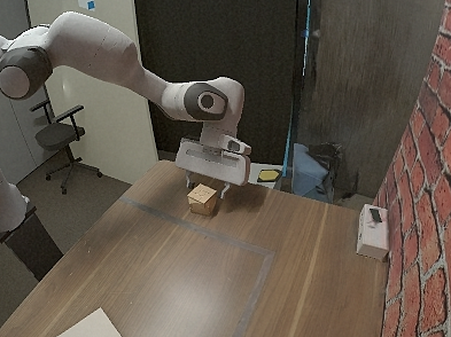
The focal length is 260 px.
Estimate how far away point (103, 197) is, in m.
1.997
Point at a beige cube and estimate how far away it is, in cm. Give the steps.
Position in the image: (200, 206)
Endpoints: (195, 214), (206, 186)
Size in pixels = sqrt((206 - 195)^2 + (214 - 186)^2) = 30 px
Physical size ≈ 7.8 cm
Distance from the camera = focal length * physical size / size in pixels = 260 * 7.8 / 30 = 67.6 cm
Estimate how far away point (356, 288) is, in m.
0.487
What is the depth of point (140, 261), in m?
0.565
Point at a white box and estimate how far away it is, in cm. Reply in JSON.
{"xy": [374, 242], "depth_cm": 52.7}
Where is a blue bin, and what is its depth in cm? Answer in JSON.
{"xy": [312, 175], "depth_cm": 158.7}
